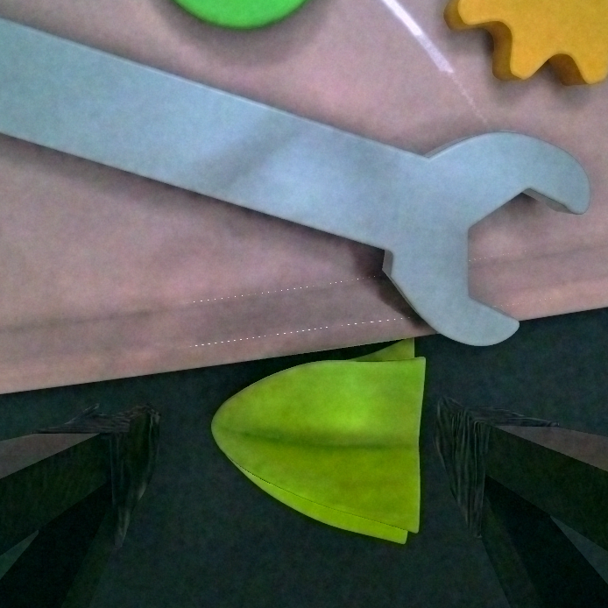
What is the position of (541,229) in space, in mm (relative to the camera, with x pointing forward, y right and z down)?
(132, 56, -18)

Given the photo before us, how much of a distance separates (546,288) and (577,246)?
1.7 cm

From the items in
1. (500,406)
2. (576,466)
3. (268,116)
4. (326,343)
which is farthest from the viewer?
(500,406)

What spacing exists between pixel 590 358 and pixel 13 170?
0.147 metres

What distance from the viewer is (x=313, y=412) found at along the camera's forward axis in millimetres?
116

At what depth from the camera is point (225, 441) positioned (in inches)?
4.81

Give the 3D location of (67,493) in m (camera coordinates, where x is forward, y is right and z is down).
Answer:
(0.085, -0.037, 0.029)

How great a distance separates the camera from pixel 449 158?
0.108 metres

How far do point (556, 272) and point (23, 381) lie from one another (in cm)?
12.3

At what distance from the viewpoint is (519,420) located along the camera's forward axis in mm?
101

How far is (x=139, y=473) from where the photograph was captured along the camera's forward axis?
11.2cm

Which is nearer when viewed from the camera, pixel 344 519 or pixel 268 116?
pixel 268 116

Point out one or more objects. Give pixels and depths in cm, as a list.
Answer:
- light gray wrench [206,152]: 10.6 cm
- green toy food [321,462]: 11.4 cm

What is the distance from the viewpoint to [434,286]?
11.4 cm

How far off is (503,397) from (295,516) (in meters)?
0.067

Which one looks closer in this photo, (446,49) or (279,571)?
(446,49)

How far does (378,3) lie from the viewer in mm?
112

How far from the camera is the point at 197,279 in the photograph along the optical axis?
0.129 metres
